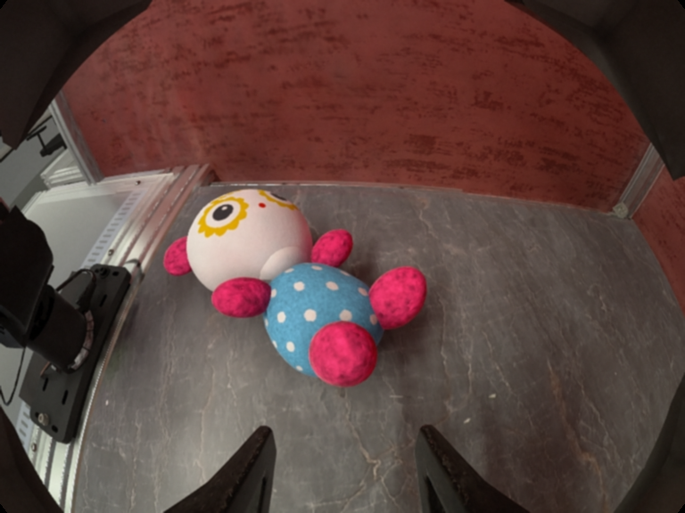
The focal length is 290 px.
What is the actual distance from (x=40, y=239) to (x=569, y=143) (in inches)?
23.85

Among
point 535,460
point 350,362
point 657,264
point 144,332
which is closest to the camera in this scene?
point 350,362

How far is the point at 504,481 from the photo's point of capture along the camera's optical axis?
0.142 metres

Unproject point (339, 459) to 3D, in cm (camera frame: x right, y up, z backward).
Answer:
(-0.2, -13.8, -16.5)

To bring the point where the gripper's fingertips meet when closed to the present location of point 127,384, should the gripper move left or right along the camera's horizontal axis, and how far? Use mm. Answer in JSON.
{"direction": "left", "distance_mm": 191}

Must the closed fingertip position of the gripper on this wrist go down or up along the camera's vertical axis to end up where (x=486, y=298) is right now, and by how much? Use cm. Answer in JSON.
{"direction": "up", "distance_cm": 2.5}

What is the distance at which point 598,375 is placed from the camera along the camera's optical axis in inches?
7.12

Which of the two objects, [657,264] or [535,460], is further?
[657,264]

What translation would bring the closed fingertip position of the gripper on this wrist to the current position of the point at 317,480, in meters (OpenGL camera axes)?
(-0.018, -0.087, -0.069)

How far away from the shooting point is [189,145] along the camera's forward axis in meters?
0.376

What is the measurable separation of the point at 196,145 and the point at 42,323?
0.323m

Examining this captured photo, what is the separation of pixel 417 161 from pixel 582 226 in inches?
10.07

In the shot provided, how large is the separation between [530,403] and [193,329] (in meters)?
0.292

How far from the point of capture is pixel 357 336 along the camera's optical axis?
0.432 ft

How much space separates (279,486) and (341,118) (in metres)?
0.382

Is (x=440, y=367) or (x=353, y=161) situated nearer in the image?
(x=440, y=367)

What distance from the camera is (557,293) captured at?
242 mm

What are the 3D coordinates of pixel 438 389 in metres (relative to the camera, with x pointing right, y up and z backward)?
(0.072, -0.100, -0.195)

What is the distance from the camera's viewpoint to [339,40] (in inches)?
10.18

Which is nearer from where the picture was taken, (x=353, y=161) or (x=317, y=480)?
(x=317, y=480)

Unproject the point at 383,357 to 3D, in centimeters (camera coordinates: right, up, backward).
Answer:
(3.2, -7.8, -21.4)

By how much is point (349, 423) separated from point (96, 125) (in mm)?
561

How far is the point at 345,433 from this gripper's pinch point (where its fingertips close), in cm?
10.9

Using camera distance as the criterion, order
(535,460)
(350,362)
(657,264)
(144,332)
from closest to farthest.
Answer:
(350,362) < (535,460) < (144,332) < (657,264)

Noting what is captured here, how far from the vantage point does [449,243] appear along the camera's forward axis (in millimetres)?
287

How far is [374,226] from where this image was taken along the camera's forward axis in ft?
0.998

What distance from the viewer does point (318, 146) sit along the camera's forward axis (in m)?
0.374
